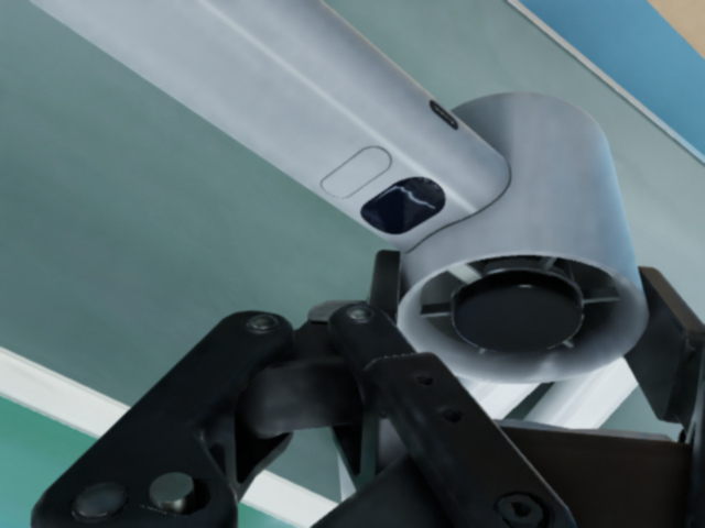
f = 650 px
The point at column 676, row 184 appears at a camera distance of 29.8 centimetres.
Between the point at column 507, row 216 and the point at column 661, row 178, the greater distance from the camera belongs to the point at column 661, row 178.
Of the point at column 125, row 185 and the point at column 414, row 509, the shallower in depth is the point at column 414, row 509.
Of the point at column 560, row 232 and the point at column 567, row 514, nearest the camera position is the point at column 567, row 514.
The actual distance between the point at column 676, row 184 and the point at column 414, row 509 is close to 26.8 centimetres.
